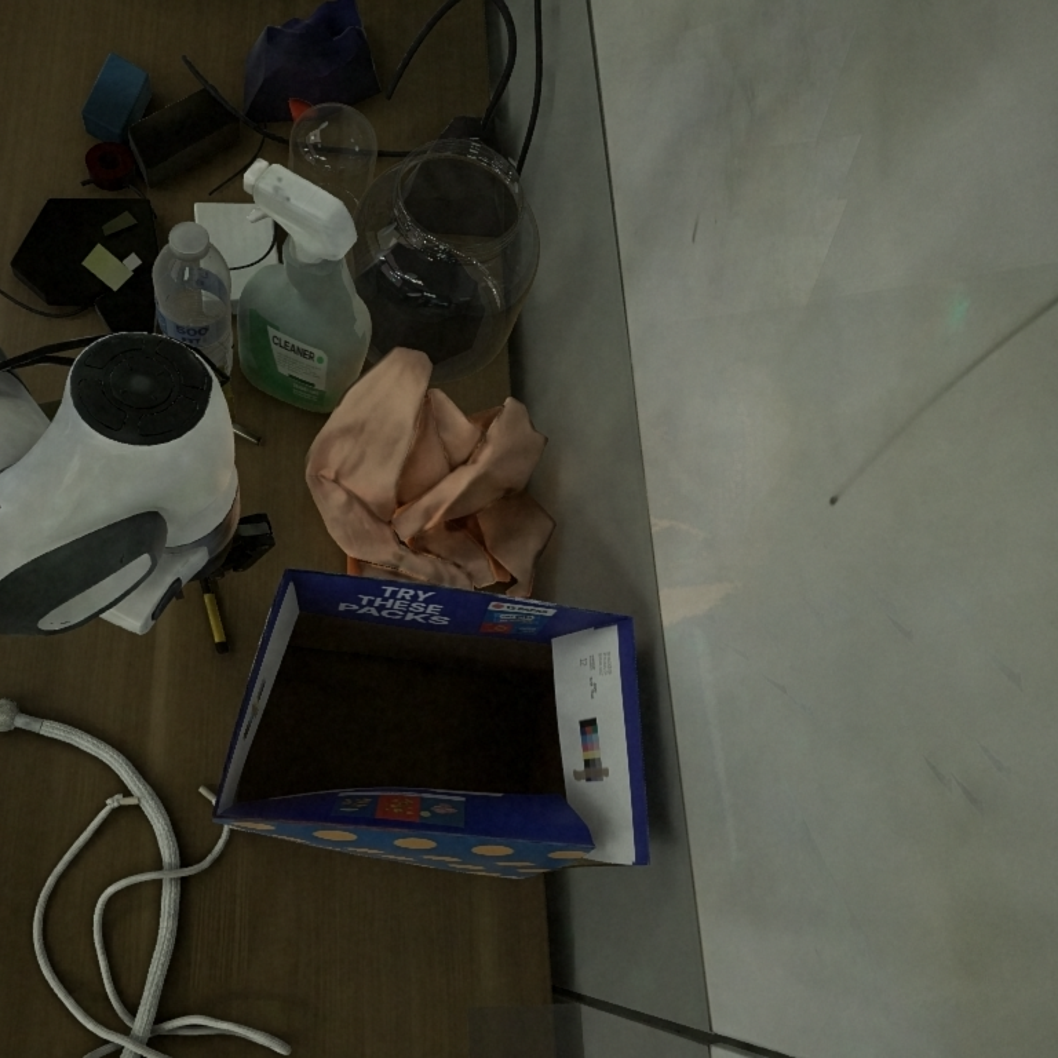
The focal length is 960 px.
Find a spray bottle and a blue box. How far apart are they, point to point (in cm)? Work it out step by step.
Spray bottle: at (292, 331), depth ≈ 81.7 cm
Blue box: at (528, 685), depth ≈ 85.5 cm
Gap across the image ≈ 37.0 cm
Depth gap = 85.5 − 81.7 = 3.8 cm
Straight-line distance = √(gap across the image² + depth gap²) = √(37.0² + 3.8²) = 37.2 cm
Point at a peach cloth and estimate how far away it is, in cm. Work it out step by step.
Position in the image: (380, 426)
Edge pixels: (322, 428), (548, 542)
Apparent size = √((548 − 322)² + (542 − 428)²) = 253 px
True size ≈ 22.8 cm
Distance from the camera = focal length × true size ÷ apparent size = 960 × 22.8 ÷ 253 = 86.5 cm
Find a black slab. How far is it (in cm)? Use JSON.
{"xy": [113, 244], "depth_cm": 94.0}
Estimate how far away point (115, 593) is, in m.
0.536
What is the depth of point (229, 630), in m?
0.844
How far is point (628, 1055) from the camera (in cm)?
68.4
